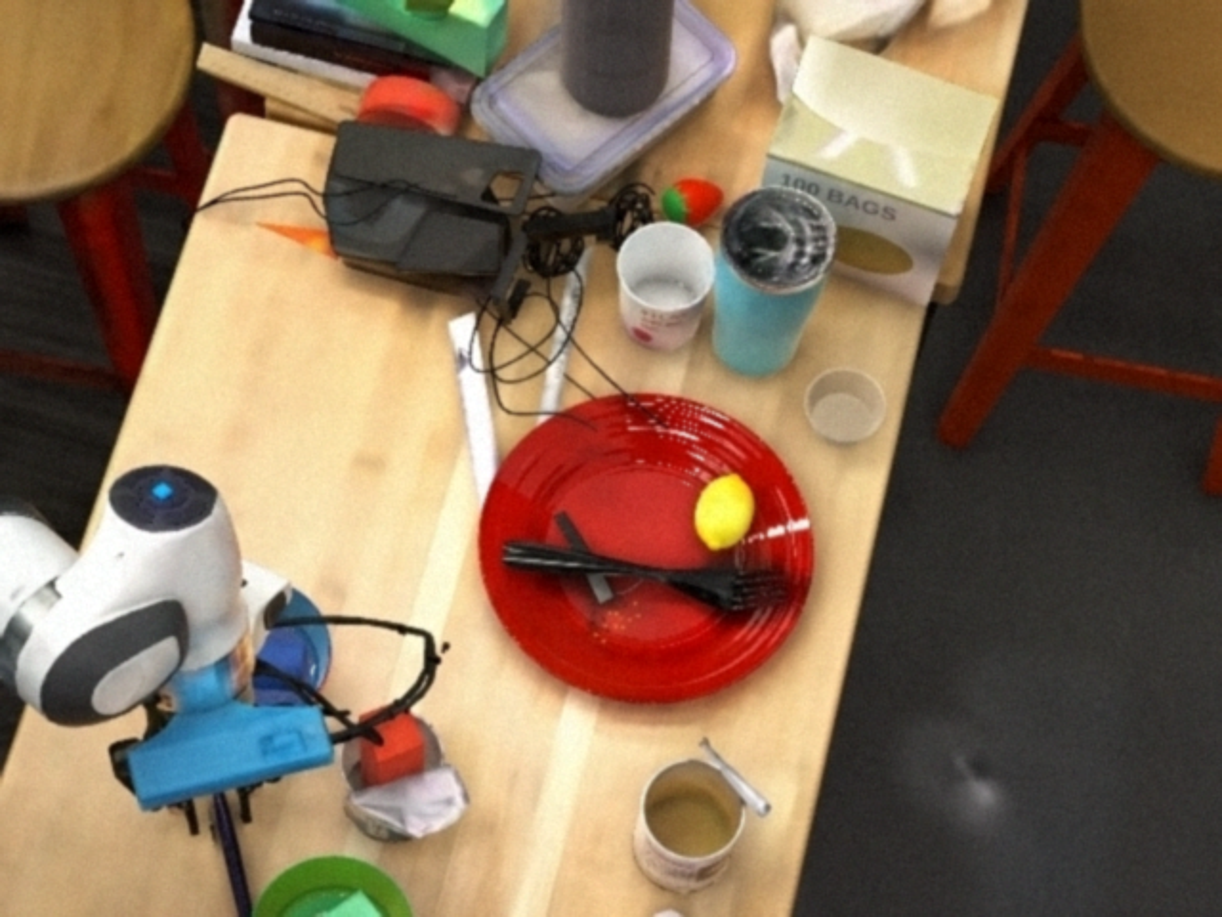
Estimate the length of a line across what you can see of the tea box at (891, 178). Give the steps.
True size ~ 15.6 cm
Edge pixels: (773, 136), (964, 204)
Size in the image = sqrt((964 - 773)**2 + (204 - 136)**2) = 203 px
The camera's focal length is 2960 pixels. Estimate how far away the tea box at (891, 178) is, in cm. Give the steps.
Depth = focal length * true size / size in the image = 2960 * 15.6 / 203 = 227.5 cm
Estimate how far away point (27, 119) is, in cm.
279.7
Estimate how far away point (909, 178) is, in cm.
228.6
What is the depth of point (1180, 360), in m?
3.534
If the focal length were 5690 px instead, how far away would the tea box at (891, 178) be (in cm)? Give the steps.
Depth = focal length * true size / size in the image = 5690 * 15.6 / 203 = 437.3 cm
